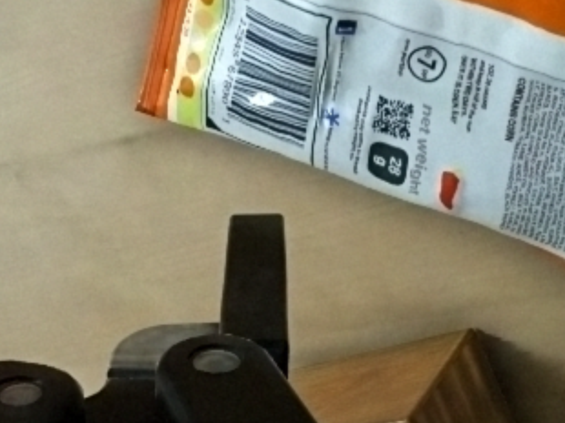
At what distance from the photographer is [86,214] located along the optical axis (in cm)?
37.8

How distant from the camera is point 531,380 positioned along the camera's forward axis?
1.097 ft

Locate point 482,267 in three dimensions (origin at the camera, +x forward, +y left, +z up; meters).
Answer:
(0.330, -0.052, -0.014)

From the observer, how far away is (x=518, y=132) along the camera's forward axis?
293 mm

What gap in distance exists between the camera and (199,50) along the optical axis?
330mm

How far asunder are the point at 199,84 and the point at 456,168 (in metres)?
0.073

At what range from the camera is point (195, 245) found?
36.5 centimetres

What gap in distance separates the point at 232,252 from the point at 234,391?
3.7 cm

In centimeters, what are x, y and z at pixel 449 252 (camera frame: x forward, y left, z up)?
(33.2, -4.4, -1.1)

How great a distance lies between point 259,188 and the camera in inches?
13.78

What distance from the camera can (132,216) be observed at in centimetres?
37.2

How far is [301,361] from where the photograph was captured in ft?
1.190

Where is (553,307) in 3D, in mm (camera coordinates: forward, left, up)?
(325, -69, -24)

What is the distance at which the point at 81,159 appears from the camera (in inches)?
14.68

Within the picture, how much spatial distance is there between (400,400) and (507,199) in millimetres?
55

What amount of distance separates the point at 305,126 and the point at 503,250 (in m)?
0.061

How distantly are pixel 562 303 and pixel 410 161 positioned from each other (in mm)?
55
